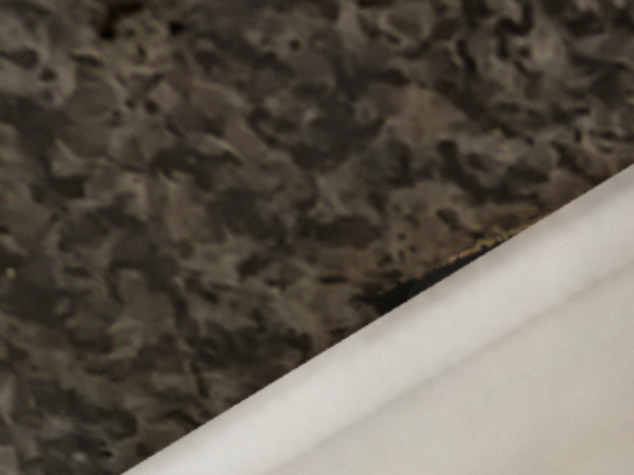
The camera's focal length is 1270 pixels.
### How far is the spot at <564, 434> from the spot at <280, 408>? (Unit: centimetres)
Around 5.7 centimetres

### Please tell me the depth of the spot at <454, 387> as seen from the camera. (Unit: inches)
Around 9.8 inches

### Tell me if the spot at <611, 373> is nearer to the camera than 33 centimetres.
Yes

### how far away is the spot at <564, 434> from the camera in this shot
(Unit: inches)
Around 9.9 inches

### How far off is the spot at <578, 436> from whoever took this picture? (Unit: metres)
Around 0.251 metres

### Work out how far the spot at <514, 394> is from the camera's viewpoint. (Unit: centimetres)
Around 24.8 centimetres

